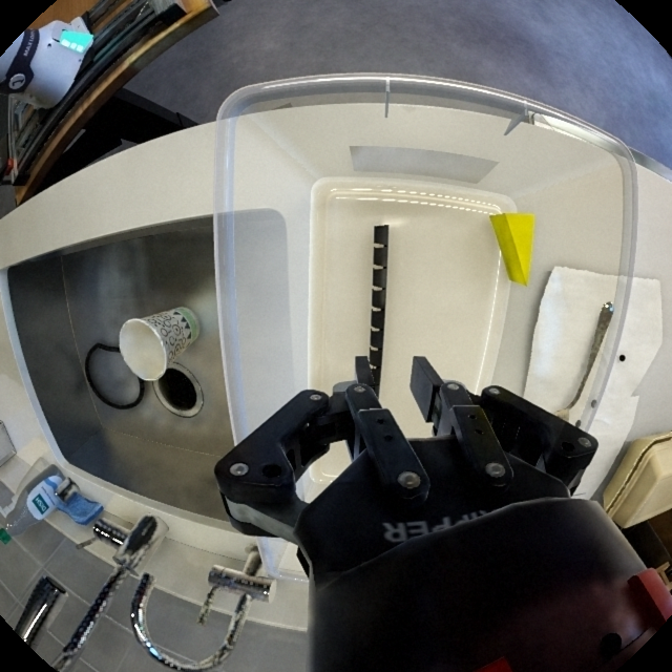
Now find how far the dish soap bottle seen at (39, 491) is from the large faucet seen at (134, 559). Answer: 0.302 m
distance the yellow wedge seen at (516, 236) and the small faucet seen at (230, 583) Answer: 0.492 m
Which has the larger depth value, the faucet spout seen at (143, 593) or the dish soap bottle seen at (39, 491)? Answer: the dish soap bottle
